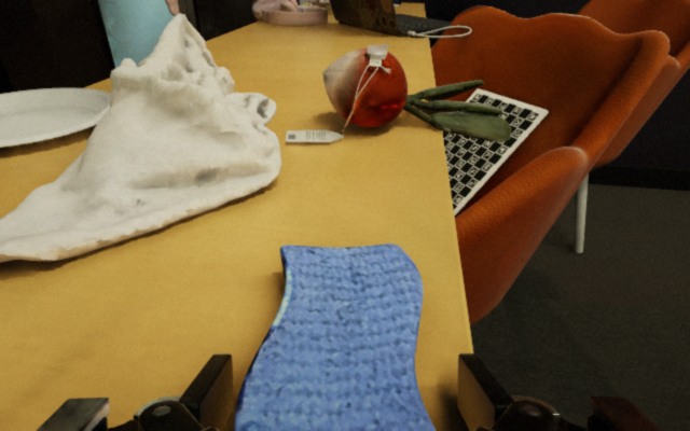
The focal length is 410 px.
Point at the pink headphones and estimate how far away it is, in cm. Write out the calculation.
Pixel: (267, 14)
Opposite edges: (252, 13), (327, 13)
Apparent size = 327 − 252 = 75 px
Real size ≈ 20.4 cm
Distance from the camera = focal length × real size / apparent size = 410 × 20.4 / 75 = 111.5 cm
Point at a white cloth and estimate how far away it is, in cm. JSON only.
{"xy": [145, 177], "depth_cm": 26.6}
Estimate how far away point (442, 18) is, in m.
1.680
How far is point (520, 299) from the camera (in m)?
1.278
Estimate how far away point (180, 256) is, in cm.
23.4
